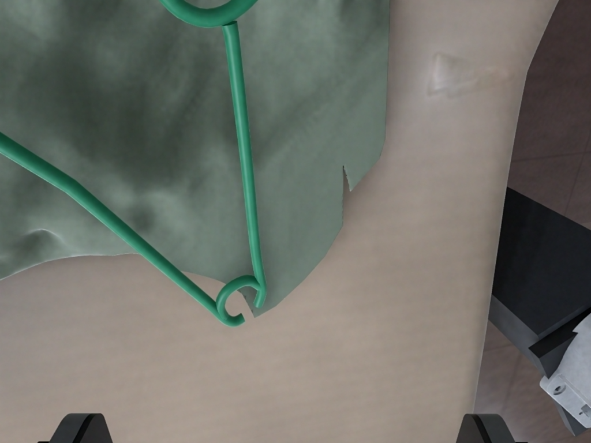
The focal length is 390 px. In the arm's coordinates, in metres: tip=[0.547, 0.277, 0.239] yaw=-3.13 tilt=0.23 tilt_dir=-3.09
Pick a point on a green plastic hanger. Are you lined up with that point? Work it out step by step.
Green plastic hanger: pixel (219, 19)
Spot straight below the gripper: (226, 172)
Error right in the image ~ -0.001 m
Error up in the image ~ 0.090 m
Image right, in the arm's axes = (cos(yaw), sin(yaw)) = (cos(-3.13), sin(-3.13)) = (-1.000, -0.012)
Image up, in the arm's axes = (-sin(yaw), cos(yaw)) = (0.012, -1.000)
Move = error right * image right + error up * image up = -0.001 * (-1.000, -0.012) + 0.090 * (0.012, -1.000) = (0.002, -0.090) m
Target = tip + move = (0.547, 0.277) + (0.002, -0.090) = (0.549, 0.187) m
Length of the move = sqrt(0.002**2 + (-0.090)**2) = 0.090 m
Lined up (within 0.02 m)? 0.090 >= 0.02, so no
